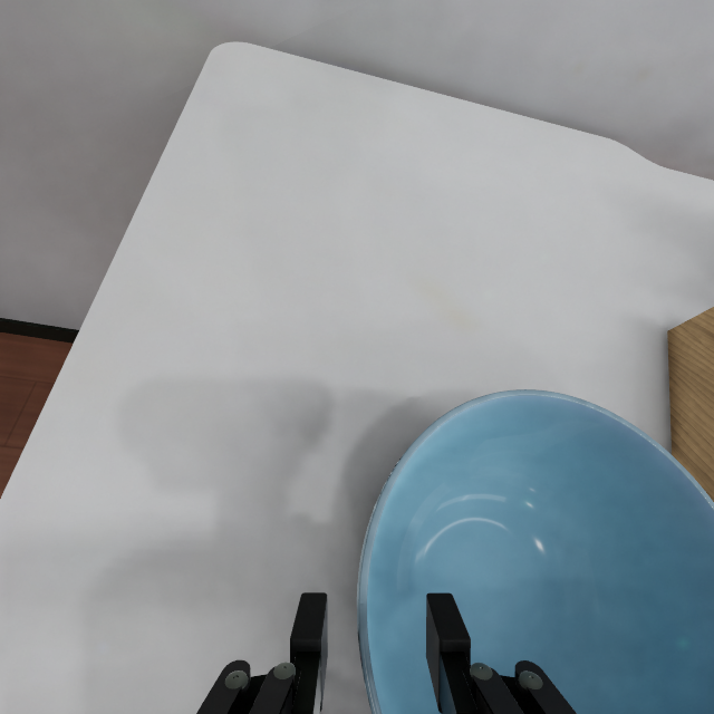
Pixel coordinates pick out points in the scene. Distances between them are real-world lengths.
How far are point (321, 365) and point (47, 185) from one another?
1.774 ft

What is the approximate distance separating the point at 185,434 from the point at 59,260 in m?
0.658

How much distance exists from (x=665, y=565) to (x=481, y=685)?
139 millimetres

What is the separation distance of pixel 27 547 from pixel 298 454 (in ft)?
0.393

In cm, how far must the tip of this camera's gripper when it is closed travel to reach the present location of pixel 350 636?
8.0

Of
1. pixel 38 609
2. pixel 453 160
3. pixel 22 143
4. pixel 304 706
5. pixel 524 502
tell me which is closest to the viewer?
pixel 304 706

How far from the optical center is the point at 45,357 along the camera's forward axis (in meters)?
0.909

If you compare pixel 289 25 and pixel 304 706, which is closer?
pixel 304 706

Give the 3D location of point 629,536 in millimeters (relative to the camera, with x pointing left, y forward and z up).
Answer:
(-126, 178, -83)

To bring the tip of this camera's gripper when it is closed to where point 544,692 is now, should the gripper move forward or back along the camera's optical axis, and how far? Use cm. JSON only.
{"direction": "back", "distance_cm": 2.9}

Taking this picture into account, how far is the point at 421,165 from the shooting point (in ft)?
1.050

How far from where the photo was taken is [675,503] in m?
0.161

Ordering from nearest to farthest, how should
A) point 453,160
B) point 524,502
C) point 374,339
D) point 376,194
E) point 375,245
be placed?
point 524,502, point 374,339, point 375,245, point 376,194, point 453,160

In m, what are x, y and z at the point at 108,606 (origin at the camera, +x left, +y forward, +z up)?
(0.104, 0.161, -0.104)

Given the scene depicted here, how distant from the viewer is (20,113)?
426mm

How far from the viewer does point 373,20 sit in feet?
1.068

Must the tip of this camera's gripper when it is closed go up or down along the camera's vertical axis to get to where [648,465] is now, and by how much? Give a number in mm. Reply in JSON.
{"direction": "up", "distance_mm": 31}

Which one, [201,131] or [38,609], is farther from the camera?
[201,131]

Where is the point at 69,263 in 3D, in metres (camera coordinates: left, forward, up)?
(0.495, 0.664, 0.161)

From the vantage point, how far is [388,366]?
9.22 inches

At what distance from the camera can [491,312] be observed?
0.878 feet

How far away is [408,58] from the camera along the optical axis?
1.142ft

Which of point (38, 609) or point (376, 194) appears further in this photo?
point (376, 194)

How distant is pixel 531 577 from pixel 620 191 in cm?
35.1

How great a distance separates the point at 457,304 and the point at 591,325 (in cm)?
10.4

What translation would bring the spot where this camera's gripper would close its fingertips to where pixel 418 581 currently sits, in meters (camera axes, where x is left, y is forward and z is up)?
(-0.024, 0.072, -0.028)

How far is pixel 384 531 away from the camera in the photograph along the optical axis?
0.549 feet
